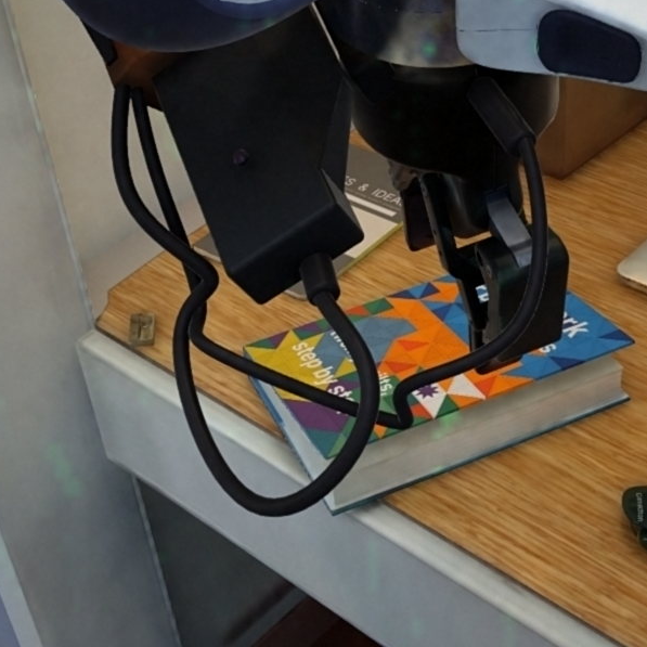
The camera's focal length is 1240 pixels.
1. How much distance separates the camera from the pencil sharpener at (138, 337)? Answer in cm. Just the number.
99.1
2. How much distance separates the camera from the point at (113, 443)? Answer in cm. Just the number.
107.5
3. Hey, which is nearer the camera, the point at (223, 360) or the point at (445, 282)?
point at (223, 360)
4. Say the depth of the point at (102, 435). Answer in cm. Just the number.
108.1
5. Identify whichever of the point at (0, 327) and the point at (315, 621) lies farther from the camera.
point at (315, 621)
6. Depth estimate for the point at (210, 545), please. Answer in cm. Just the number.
139.4
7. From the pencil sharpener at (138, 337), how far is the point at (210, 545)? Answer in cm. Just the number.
46.8
